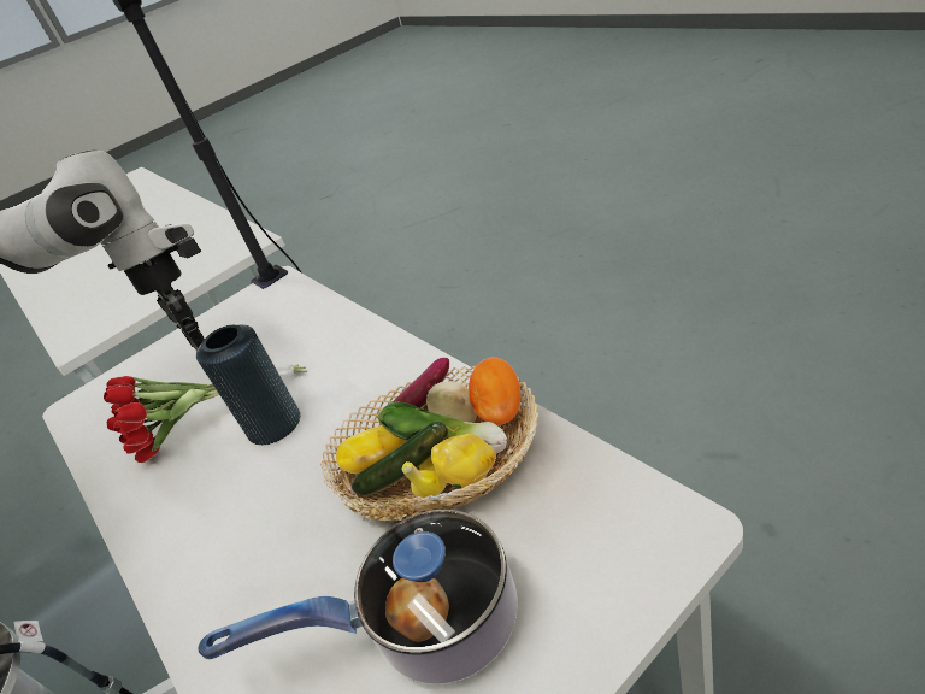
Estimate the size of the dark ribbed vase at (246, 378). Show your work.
Physical span ≈ 20.6 cm
Opposite edges: (215, 330), (285, 437)
Span in pixels = √((285 − 215)² + (437 − 330)²) = 128 px
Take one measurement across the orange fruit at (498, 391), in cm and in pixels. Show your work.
Physical span ≈ 7.4 cm
Opposite edges: (468, 391), (520, 391)
Span in pixels = 520 − 468 = 52 px
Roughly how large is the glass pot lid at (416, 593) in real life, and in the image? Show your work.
Physical span ≈ 17.0 cm
Opposite edges: (373, 637), (486, 524)
Span in pixels = √((486 − 373)² + (637 − 524)²) = 160 px
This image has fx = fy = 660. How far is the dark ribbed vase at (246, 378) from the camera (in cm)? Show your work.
Distance from the camera = focal length × physical span / span in pixels = 660 × 20.6 / 128 = 106.2 cm
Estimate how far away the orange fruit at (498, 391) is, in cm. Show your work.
Distance from the camera = focal length × physical span / span in pixels = 660 × 7.4 / 52 = 93.9 cm
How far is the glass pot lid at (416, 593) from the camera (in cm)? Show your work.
Distance from the camera = focal length × physical span / span in pixels = 660 × 17.0 / 160 = 70.1 cm
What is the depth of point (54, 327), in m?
1.643
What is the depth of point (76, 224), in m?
0.922
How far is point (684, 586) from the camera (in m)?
0.733
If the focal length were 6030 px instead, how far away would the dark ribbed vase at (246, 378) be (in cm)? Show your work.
Distance from the camera = focal length × physical span / span in pixels = 6030 × 20.6 / 128 = 970.5 cm
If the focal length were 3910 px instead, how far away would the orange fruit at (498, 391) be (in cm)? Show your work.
Distance from the camera = focal length × physical span / span in pixels = 3910 × 7.4 / 52 = 556.4 cm
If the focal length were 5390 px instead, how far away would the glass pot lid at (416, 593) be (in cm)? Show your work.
Distance from the camera = focal length × physical span / span in pixels = 5390 × 17.0 / 160 = 572.7 cm
